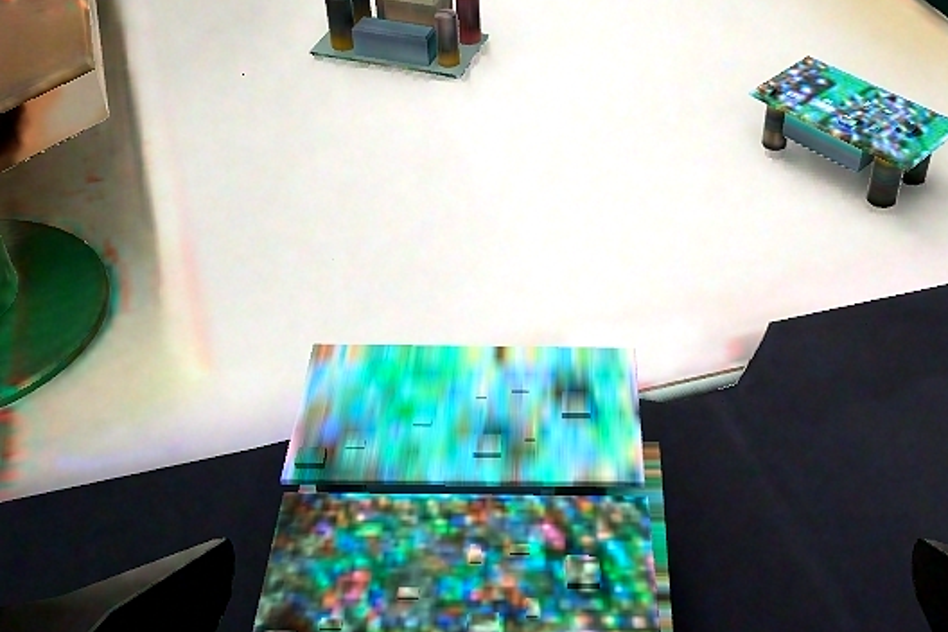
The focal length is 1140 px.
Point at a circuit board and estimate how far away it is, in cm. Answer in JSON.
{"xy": [410, 27], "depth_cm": 42.5}
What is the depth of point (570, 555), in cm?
18.0
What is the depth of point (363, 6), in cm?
44.2
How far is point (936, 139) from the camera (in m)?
0.357
